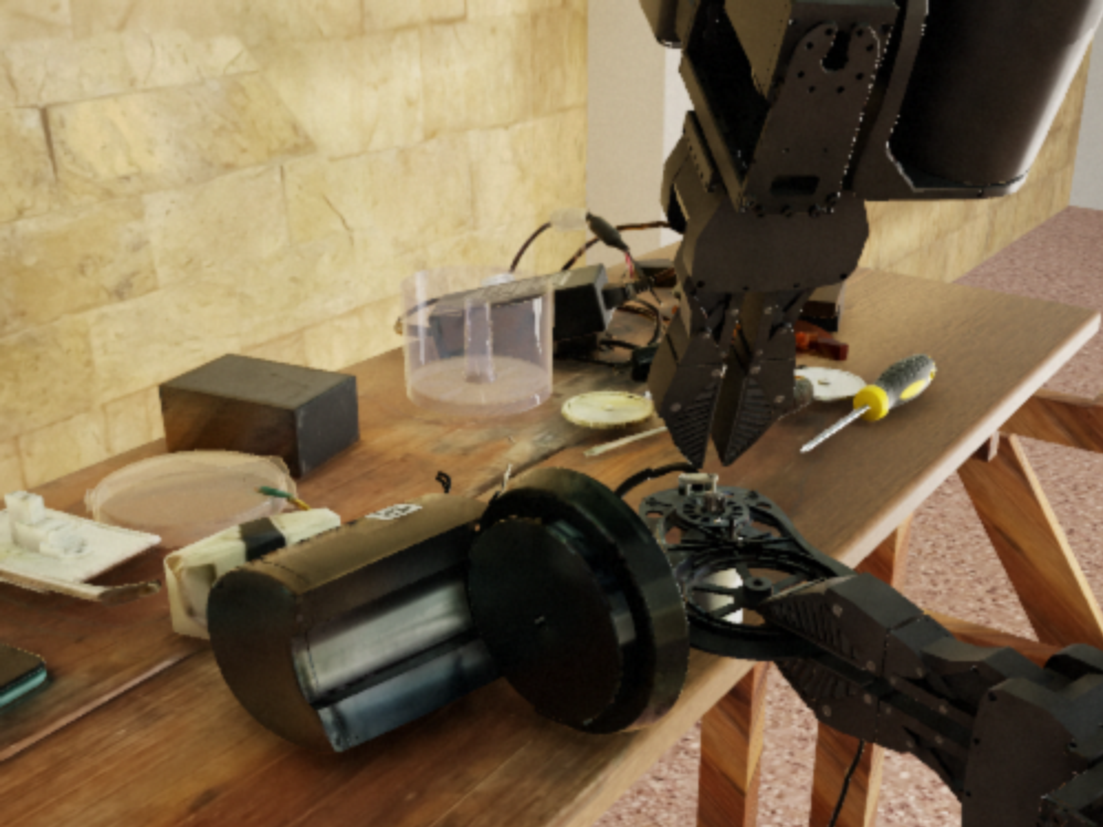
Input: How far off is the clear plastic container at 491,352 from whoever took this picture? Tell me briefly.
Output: About 99.5 centimeters from the camera.
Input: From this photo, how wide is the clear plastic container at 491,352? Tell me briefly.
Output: Maybe 11.0 centimeters.
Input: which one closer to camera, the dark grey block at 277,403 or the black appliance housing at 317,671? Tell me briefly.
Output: Closer: the black appliance housing
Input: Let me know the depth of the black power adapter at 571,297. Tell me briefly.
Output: Depth: 109.1 centimeters.
